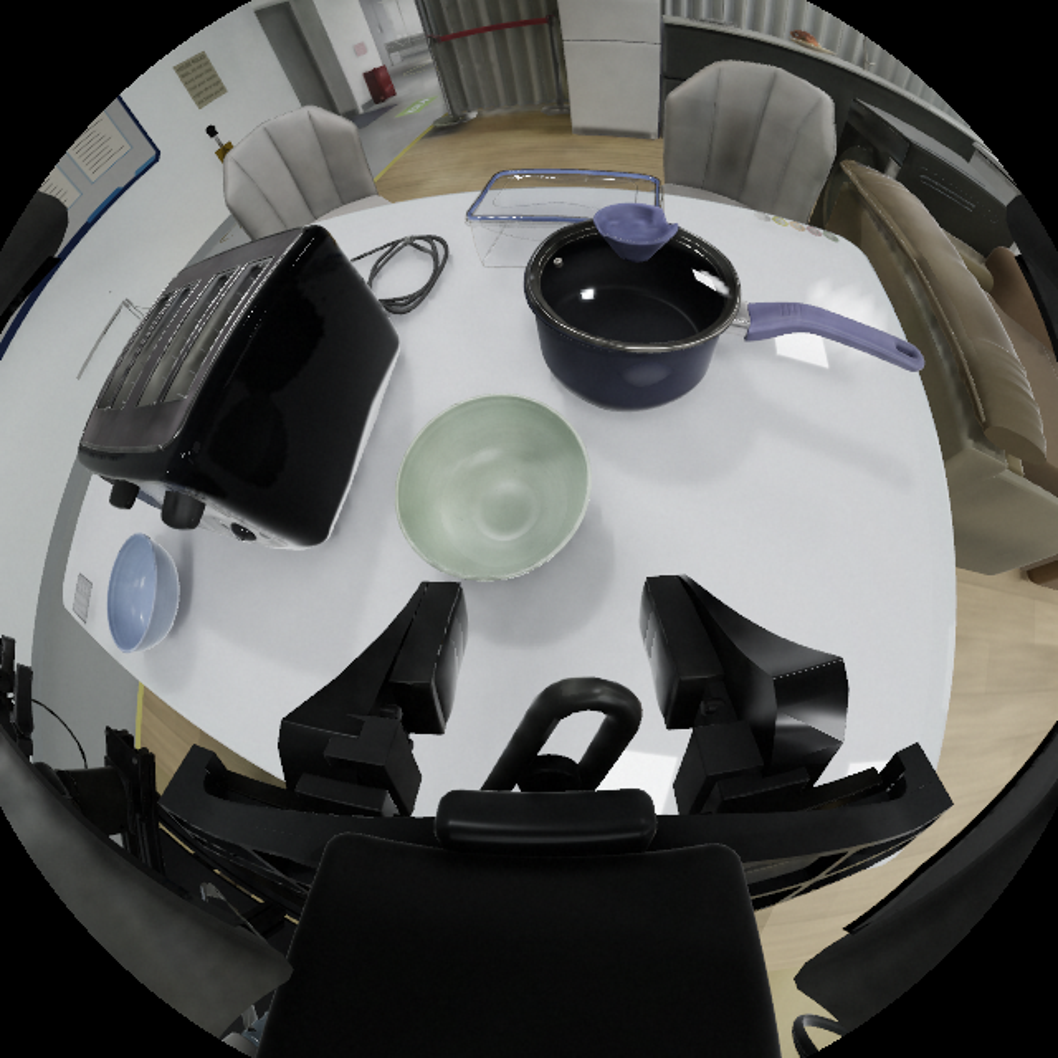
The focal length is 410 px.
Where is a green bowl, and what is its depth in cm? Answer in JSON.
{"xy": [485, 485], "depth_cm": 31.5}
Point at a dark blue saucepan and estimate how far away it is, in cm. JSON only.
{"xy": [619, 387], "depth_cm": 28.8}
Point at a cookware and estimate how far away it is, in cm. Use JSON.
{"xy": [638, 300], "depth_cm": 23.5}
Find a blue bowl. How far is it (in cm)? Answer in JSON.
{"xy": [131, 617], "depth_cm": 31.6}
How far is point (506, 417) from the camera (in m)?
0.297
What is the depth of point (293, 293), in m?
0.217
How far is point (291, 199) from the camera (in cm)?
90.7
